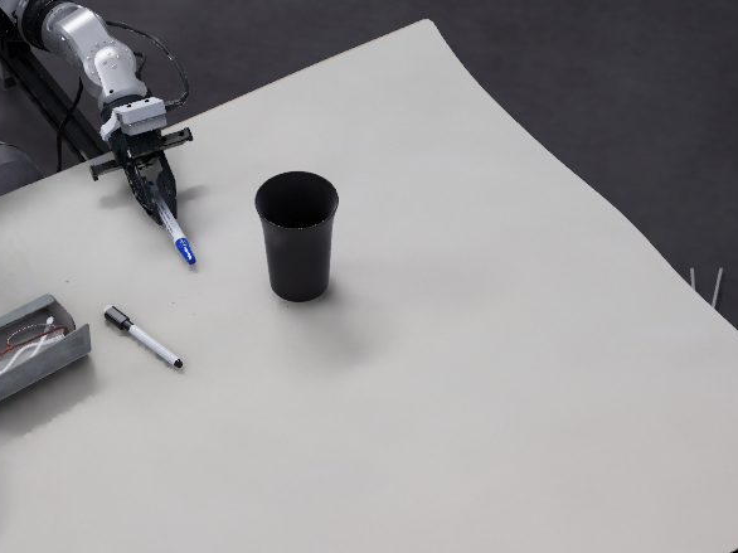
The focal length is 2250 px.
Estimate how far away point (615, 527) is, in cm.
213.1
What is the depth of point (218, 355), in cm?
228.3
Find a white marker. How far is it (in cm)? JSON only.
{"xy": [116, 318], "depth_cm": 230.2}
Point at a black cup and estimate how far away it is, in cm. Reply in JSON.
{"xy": [309, 216], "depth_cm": 232.1}
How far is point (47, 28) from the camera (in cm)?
244.8
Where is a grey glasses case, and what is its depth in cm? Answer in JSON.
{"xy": [40, 364], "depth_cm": 223.3}
